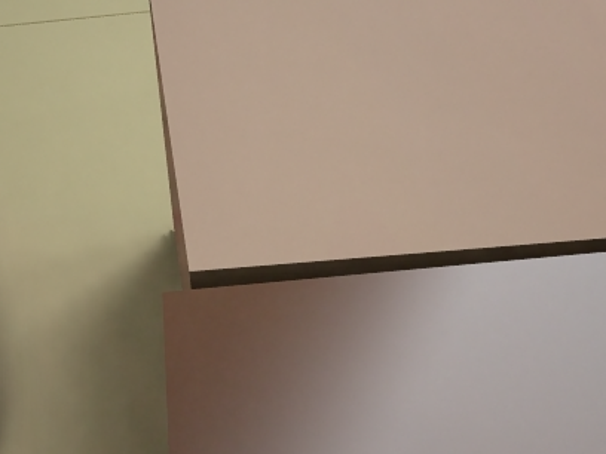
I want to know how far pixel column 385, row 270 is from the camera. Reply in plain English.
Close to 397 millimetres.
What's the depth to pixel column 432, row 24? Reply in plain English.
Estimated at 498 millimetres.
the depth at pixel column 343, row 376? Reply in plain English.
It's 352 millimetres away.
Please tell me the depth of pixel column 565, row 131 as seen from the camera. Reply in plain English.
Looks like 443 millimetres.
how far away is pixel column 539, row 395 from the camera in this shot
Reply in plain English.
347 millimetres or so.
